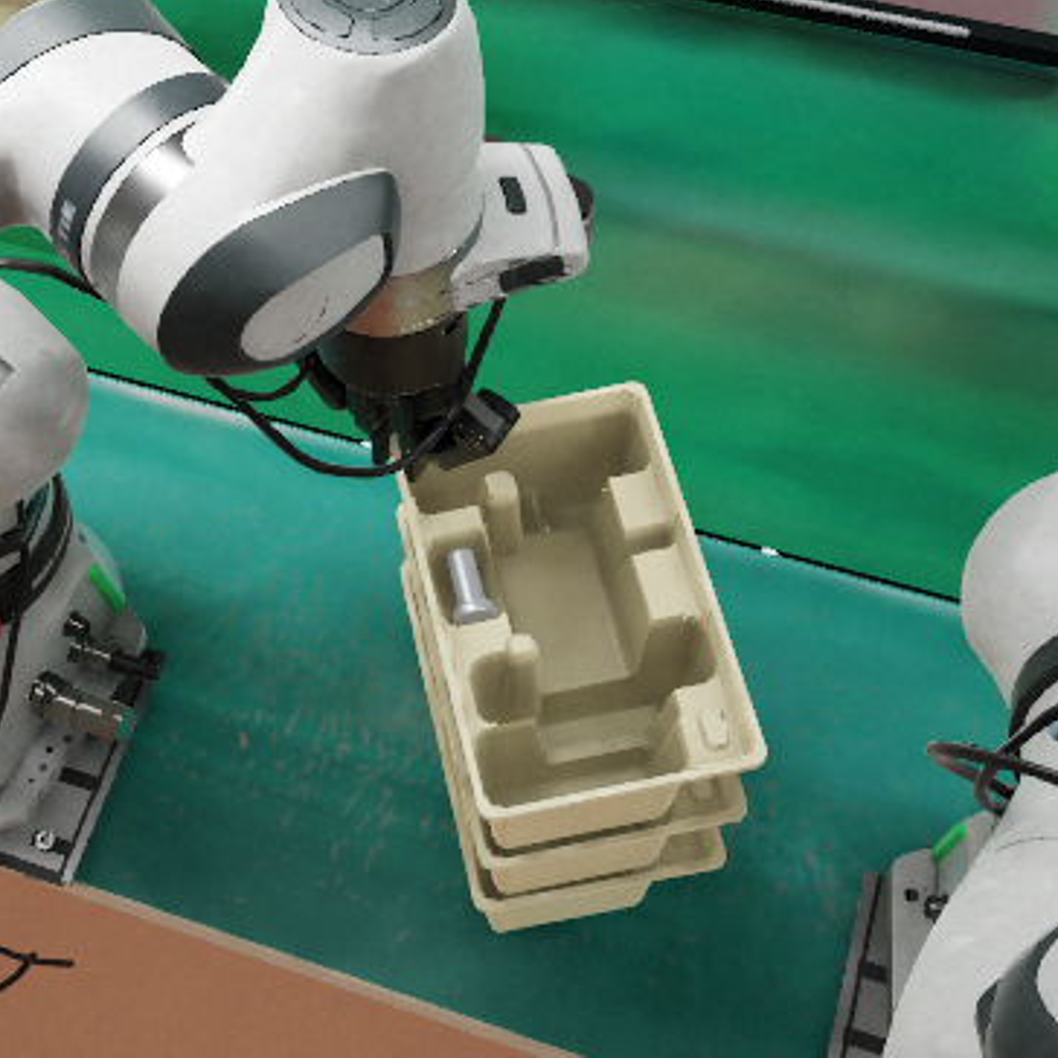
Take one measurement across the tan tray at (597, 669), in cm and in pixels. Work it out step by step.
Actual size ≈ 14.1 cm
Opposite edges: (442, 659), (706, 571)
Apparent size = √((706 - 442)² + (659 - 571)²) = 278 px
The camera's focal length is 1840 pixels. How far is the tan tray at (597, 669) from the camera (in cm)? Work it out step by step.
Depth = focal length × actual size / apparent size = 1840 × 14.1 / 278 = 93.3 cm
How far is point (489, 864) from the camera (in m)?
0.944
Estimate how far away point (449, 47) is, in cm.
68.7
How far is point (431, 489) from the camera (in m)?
1.034
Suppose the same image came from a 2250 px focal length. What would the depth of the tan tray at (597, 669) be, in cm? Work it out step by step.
Depth = focal length × actual size / apparent size = 2250 × 14.1 / 278 = 114.1 cm
